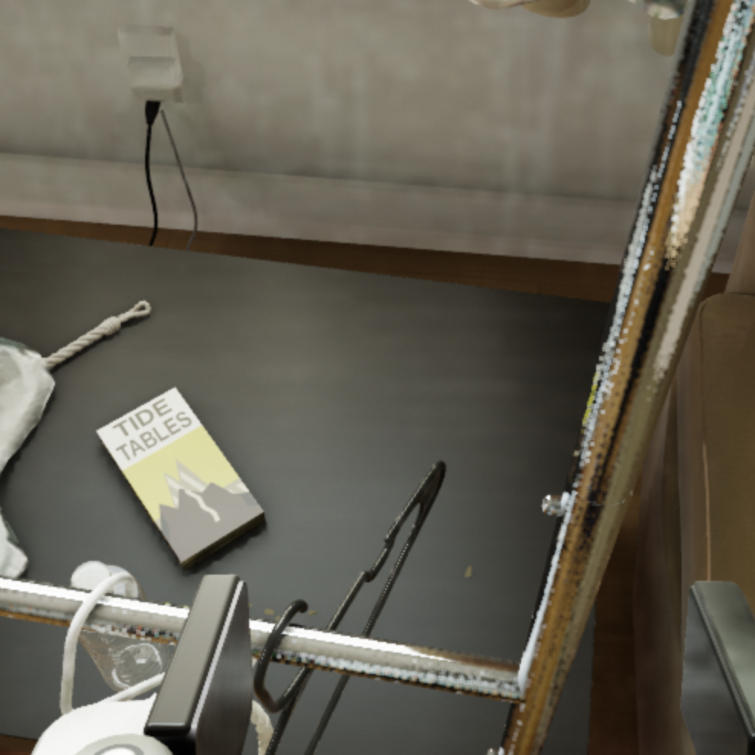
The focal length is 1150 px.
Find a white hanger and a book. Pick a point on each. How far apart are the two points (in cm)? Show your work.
White hanger: pixel (68, 654), depth ≈ 63.0 cm
Book: pixel (190, 489), depth ≈ 112.2 cm
Offset across the image ≈ 3.8 cm
Depth offset = 112.2 − 63.0 = 49.2 cm
Distance = √(offset across the image² + depth offset²) = √(3.8² + 49.2²) = 49.3 cm
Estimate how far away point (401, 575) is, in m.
1.093
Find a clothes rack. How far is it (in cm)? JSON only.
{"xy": [659, 274], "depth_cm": 31.4}
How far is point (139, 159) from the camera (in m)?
1.808
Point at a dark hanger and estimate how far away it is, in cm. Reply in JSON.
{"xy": [430, 486], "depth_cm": 87.2}
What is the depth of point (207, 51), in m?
1.601
